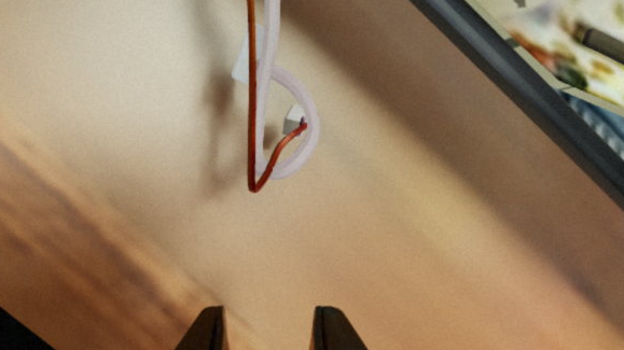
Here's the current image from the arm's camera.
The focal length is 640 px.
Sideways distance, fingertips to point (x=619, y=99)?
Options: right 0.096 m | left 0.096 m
right 0.096 m
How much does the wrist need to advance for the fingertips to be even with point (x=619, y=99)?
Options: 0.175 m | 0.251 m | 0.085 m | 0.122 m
0.085 m
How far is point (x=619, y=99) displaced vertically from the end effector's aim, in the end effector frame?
Up 0.003 m.
